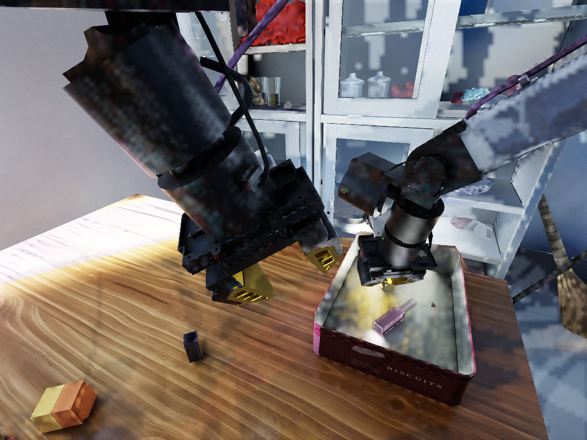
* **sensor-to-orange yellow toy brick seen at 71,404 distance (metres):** 0.295
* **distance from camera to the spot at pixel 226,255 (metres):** 0.168
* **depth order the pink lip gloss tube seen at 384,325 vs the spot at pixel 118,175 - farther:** spot at pixel 118,175
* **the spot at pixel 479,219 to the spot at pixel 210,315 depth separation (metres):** 0.976
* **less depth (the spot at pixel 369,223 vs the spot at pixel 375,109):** spot at pixel 369,223
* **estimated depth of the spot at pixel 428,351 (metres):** 0.369
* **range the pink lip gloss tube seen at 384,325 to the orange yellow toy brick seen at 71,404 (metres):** 0.386
